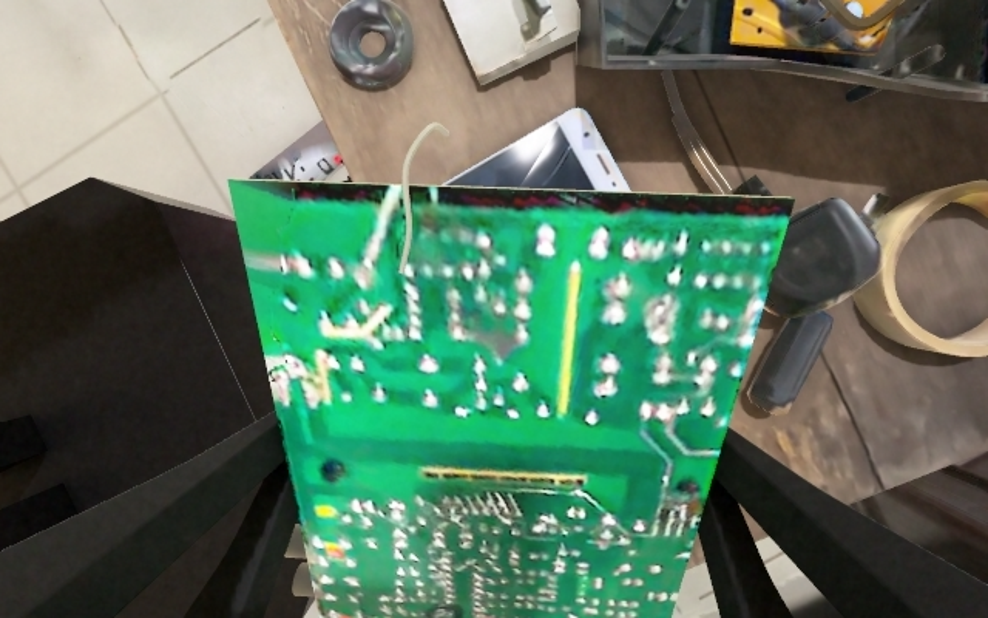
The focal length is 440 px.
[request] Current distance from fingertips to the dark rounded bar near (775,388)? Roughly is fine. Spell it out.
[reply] eighteen centimetres
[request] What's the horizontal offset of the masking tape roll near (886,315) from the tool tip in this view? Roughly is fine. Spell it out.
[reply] right nineteen centimetres
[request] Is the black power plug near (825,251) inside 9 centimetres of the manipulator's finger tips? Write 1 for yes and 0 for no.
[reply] 0
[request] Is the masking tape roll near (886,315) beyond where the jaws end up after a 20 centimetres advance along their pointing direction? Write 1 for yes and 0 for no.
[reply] 0
